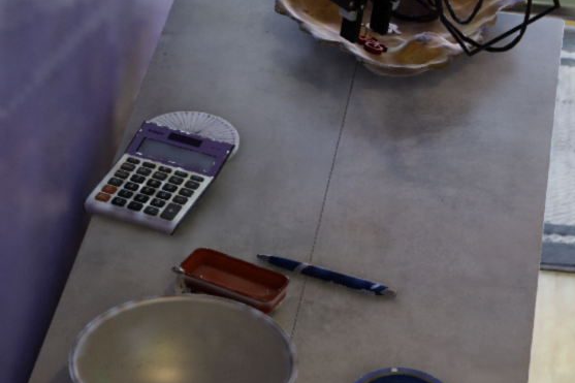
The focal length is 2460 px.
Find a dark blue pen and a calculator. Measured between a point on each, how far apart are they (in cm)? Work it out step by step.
Dark blue pen: at (372, 288), depth ≈ 234.8 cm
Calculator: at (171, 161), depth ≈ 249.1 cm
Offset across the image ≈ 23.9 cm
Depth offset = 249.1 − 234.8 = 14.3 cm
Distance = √(offset across the image² + depth offset²) = √(23.9² + 14.3²) = 27.9 cm
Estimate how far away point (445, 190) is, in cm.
251.6
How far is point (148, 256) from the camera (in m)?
2.382
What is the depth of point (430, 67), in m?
2.630
